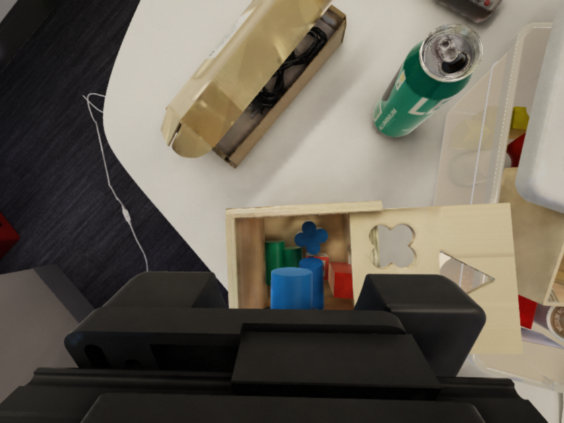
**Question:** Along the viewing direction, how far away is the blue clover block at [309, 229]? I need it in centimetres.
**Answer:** ~25.9 cm

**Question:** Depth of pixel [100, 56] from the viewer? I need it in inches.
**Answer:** ~48.5 in

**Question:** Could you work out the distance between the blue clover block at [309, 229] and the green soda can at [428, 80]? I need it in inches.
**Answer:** ~7.6 in

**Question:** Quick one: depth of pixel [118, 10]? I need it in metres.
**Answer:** ~1.225 m

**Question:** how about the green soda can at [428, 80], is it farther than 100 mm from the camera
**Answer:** yep

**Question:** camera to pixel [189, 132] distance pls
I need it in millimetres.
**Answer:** ~219 mm

